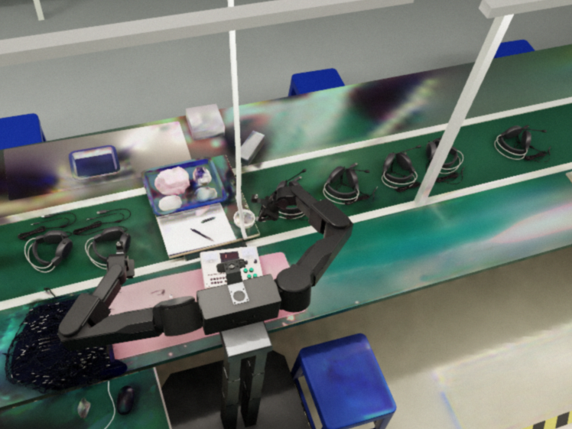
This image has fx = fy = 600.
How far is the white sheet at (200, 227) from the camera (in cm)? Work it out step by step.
Real span ≈ 29.4 cm
Endpoints: (162, 236), (228, 221)
Apparent span = √((228 − 162)² + (236 − 221)²) = 68 px
Distance from the camera = focal length × real span ÷ apparent span = 600 × 29.4 ÷ 68 = 259.4 cm
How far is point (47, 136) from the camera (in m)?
3.896
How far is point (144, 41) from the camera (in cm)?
146.4
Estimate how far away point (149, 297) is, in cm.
249.9
